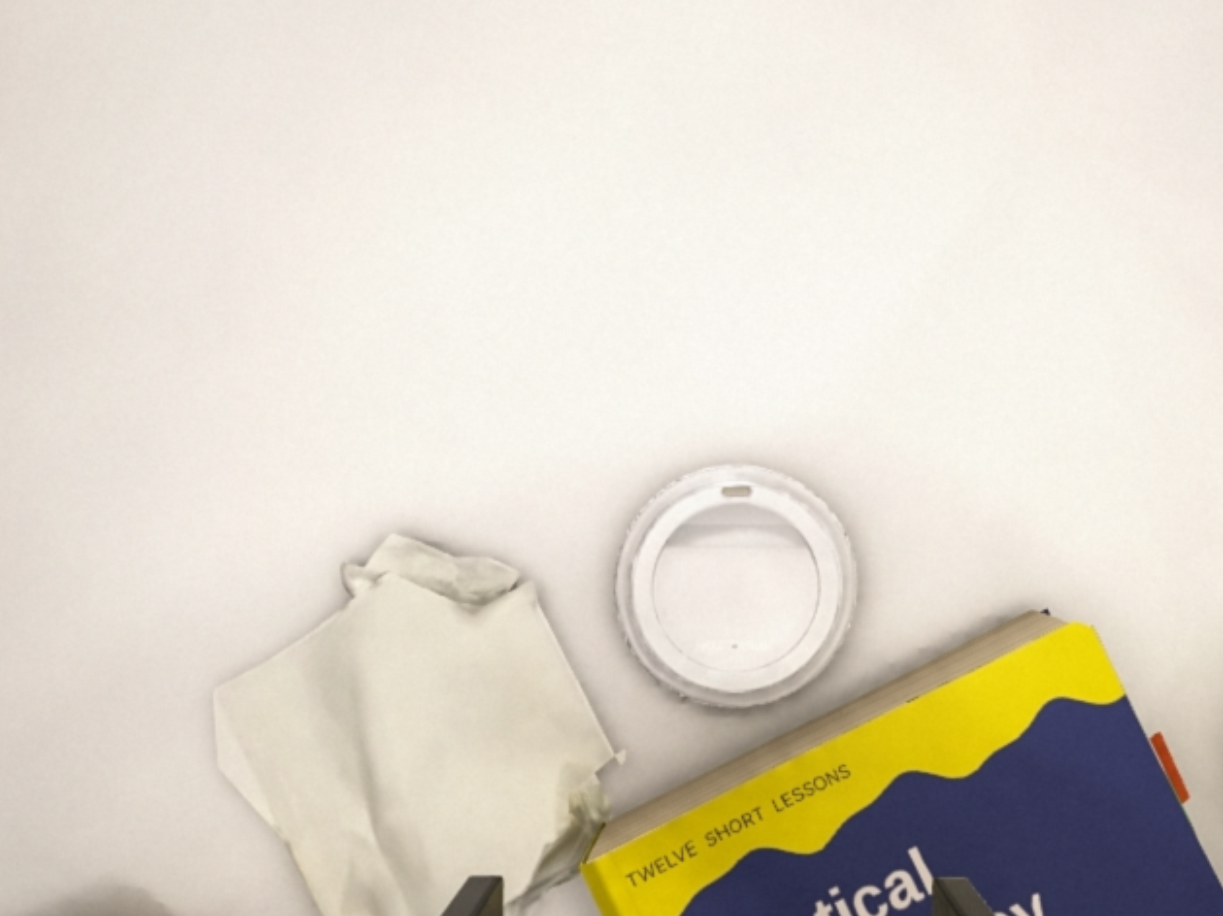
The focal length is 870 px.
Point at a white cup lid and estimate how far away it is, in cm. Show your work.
Position in the image: (748, 618)
Edge pixels: (648, 672), (821, 499)
Size in the image = √((821 - 648)² + (672 - 499)²) = 245 px
Actual size ≈ 9.0 cm
Depth = focal length × actual size / size in the image = 870 × 9.0 / 245 = 32.0 cm
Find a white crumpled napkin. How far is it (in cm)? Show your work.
Position in the image: (383, 742)
Edge pixels: (287, 851), (574, 677)
Size in the image = √((574 - 287)² + (851 - 677)²) = 336 px
Actual size ≈ 12.1 cm
Depth = focal length × actual size / size in the image = 870 × 12.1 / 336 = 31.3 cm
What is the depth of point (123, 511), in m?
0.327
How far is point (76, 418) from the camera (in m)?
0.329
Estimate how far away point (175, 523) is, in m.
0.327
